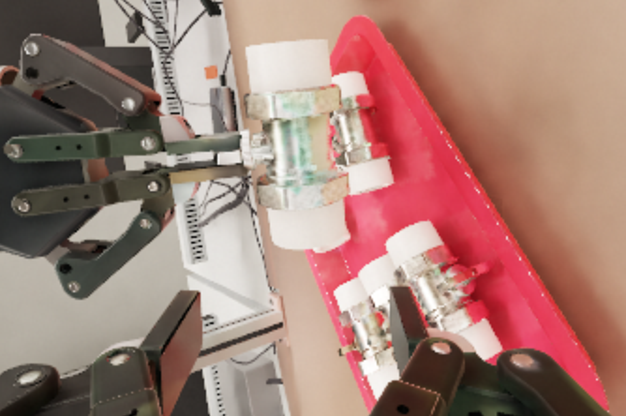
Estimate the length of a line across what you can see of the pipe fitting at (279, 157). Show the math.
Real size ≈ 10.1 cm
Edge pixels: (269, 43), (288, 249)
Size in pixels = √((288 - 269)² + (249 - 43)²) = 207 px
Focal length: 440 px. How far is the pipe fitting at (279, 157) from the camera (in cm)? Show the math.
Depth = focal length · real size / size in pixels = 440 · 10.1 / 207 = 21.5 cm
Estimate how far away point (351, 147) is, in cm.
37.7
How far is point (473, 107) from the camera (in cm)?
31.5
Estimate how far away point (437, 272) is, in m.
0.320
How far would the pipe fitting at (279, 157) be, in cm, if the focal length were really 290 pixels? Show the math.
Depth = focal length · real size / size in pixels = 290 · 10.1 / 207 = 14.1 cm
